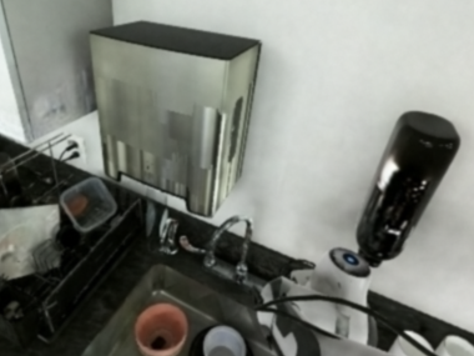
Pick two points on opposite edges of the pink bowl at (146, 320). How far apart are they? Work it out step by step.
True size ≈ 14.8 cm
Edges: (135, 330), (187, 330)
Size in pixels = 187 - 135 = 52 px
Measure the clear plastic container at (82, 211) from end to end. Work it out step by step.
True size ≈ 14.6 cm
Edges: (68, 216), (108, 191)
Size in pixels = √((108 - 68)² + (216 - 191)²) = 47 px
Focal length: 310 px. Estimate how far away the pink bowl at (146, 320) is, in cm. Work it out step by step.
Distance from the camera = focal length × true size / size in pixels = 310 × 14.8 / 52 = 88.2 cm
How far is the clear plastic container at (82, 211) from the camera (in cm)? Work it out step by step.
Distance from the camera = focal length × true size / size in pixels = 310 × 14.6 / 47 = 96.3 cm
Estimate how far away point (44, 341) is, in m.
0.776
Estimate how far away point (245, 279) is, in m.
0.939
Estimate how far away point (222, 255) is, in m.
1.036
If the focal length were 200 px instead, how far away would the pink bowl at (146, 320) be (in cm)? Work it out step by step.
Distance from the camera = focal length × true size / size in pixels = 200 × 14.8 / 52 = 56.9 cm
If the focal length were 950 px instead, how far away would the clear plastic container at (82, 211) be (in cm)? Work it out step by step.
Distance from the camera = focal length × true size / size in pixels = 950 × 14.6 / 47 = 295.1 cm
